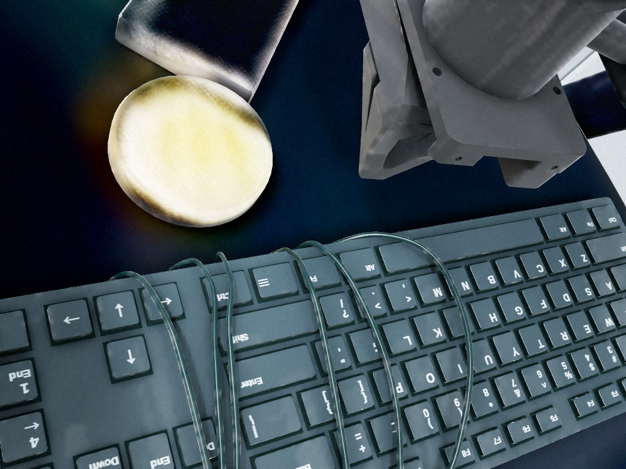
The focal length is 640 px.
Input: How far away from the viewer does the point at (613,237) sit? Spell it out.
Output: Four hundred six millimetres
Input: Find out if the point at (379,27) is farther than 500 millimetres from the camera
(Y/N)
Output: N
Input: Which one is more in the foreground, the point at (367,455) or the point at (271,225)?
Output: The point at (367,455)
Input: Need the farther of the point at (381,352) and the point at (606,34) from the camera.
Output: The point at (381,352)
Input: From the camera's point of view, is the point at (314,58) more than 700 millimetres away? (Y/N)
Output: N
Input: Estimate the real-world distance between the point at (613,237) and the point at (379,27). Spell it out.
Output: Two hundred thirty-five millimetres
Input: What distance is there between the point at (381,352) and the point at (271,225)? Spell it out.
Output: Eighty-nine millimetres
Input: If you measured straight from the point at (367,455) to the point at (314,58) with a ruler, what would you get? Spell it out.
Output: Two hundred thirty-nine millimetres
